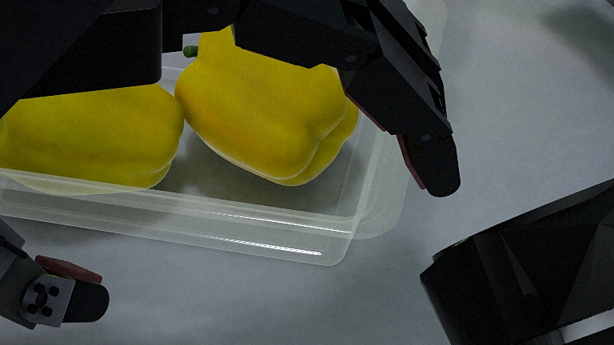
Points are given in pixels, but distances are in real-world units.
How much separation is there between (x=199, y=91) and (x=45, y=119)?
7.5cm

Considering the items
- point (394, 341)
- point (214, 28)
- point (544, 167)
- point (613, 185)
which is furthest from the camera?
point (544, 167)

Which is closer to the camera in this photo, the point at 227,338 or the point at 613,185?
the point at 613,185

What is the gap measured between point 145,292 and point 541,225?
573 mm

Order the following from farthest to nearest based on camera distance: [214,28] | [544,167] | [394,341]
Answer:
[544,167]
[394,341]
[214,28]

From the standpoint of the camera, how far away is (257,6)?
0.84 metres

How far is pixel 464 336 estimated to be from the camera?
493 millimetres

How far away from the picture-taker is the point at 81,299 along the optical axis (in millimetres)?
880

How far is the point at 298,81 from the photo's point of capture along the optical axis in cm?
103.8

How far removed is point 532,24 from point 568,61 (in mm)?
33

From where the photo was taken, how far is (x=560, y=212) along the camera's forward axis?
1.538 ft

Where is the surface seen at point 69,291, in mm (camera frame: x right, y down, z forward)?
(-91, 46, 865)

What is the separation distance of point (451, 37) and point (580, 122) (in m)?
0.09

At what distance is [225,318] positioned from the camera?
3.336 ft

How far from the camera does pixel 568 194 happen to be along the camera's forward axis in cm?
107.6

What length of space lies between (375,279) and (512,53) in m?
0.17

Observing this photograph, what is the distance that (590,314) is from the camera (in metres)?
0.46

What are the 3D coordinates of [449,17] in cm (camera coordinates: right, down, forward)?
(7.4, -8.1, 117.0)

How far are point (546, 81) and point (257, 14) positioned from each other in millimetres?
321

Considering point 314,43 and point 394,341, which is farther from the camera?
point 394,341

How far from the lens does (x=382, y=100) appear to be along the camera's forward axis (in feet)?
2.92

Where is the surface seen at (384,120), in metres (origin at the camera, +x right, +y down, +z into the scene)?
(0.031, -0.021, 0.897)

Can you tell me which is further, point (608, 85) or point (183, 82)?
point (608, 85)
